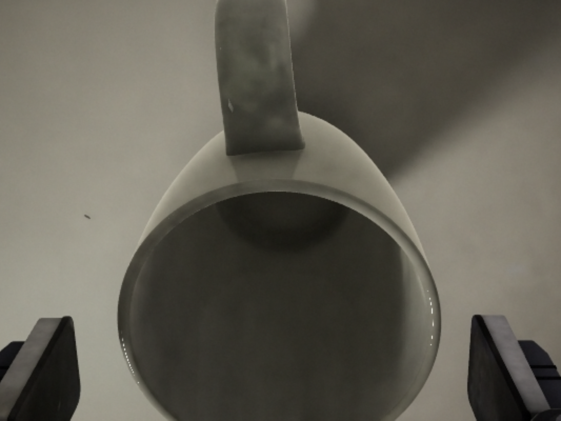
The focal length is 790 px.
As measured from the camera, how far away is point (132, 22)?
25.1 centimetres

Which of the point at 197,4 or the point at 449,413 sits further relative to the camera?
the point at 449,413

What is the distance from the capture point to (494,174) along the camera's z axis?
0.880 ft

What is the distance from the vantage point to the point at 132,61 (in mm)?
255

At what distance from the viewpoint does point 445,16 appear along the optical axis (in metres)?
0.249

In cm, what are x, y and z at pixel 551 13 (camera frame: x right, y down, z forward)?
(8.5, -6.2, 24.8)

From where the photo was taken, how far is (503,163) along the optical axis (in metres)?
0.267

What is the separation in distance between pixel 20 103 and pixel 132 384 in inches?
4.43

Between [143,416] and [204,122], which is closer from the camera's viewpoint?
[204,122]

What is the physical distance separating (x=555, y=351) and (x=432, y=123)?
0.332ft

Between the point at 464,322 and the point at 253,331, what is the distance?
0.097 m

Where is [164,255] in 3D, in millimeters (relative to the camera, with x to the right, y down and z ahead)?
(-31, 12, 211)

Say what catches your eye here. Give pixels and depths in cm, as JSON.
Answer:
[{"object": "white mug", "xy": [313, 227], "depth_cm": 26.8}]

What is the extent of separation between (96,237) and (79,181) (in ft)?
0.069

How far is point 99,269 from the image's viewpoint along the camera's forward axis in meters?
0.283

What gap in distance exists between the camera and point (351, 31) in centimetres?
25.1

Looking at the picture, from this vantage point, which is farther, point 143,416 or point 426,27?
point 143,416

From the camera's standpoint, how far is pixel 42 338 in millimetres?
160
